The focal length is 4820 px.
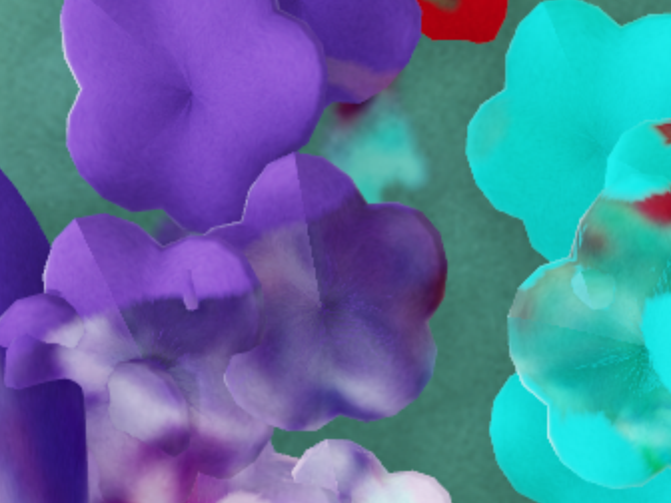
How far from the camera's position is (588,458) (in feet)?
2.137

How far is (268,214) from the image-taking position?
0.642 meters

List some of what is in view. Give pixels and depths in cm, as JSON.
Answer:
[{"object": "purple flower", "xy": [106, 278], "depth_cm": 63.7}, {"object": "teal flower", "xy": [610, 398], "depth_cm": 65.0}]

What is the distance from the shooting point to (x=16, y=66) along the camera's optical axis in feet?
2.244

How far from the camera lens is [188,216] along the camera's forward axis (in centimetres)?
66.1

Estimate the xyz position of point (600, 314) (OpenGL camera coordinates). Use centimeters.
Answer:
(3.5, -0.8, -64.5)

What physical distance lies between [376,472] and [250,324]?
29 millimetres

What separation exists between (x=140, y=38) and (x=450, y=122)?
5.3 cm

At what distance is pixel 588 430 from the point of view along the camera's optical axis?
2.136 feet

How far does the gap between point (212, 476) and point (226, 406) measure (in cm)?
1.3

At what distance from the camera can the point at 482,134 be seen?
0.661 meters

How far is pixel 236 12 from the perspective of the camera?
0.645m

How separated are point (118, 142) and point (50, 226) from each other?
2.9 centimetres

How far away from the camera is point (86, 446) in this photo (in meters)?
0.645

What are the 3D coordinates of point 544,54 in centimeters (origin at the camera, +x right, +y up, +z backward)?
(2.9, 2.7, -66.0)
